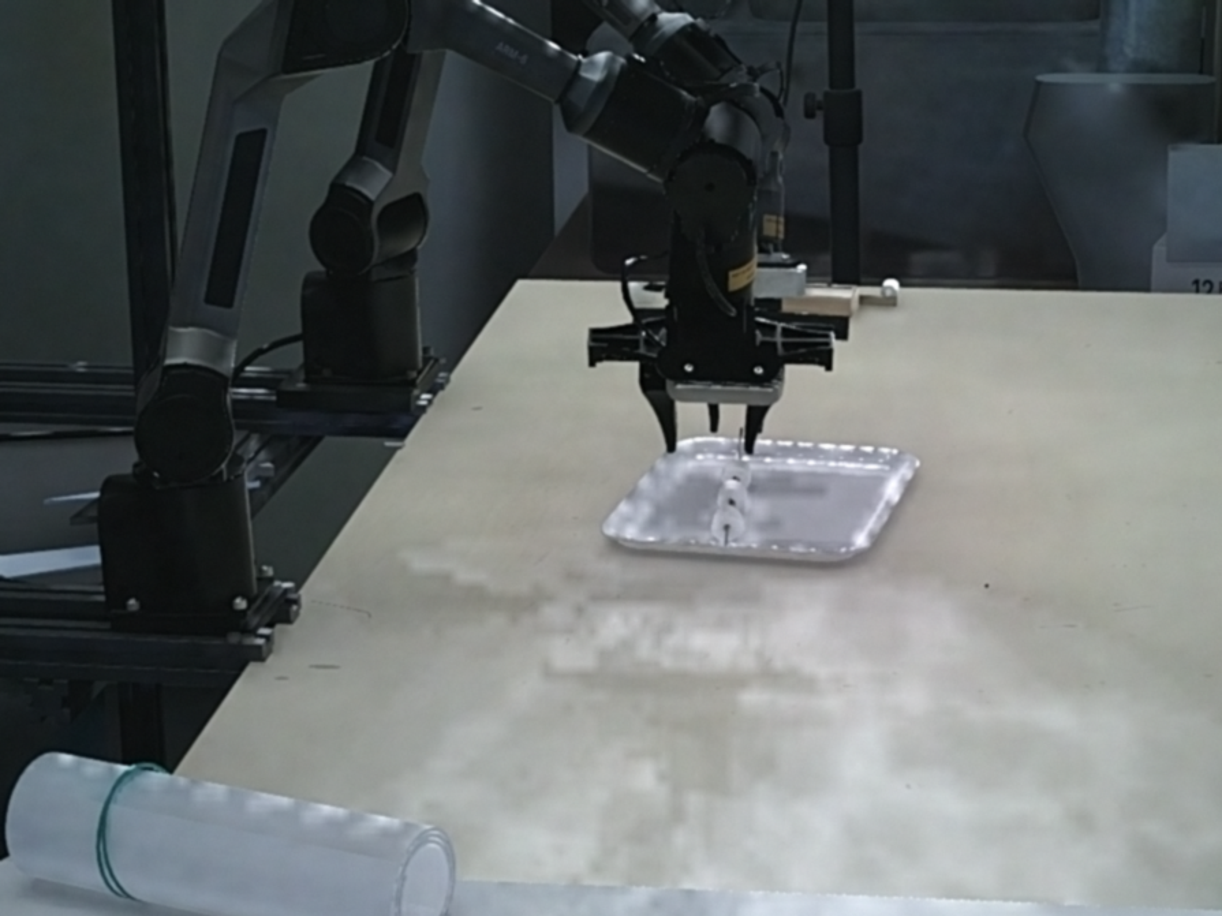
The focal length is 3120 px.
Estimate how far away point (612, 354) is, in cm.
208.7
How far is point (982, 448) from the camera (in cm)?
244.5
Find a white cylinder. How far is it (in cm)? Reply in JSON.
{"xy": [358, 868], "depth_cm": 153.2}
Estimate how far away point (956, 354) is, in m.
2.723
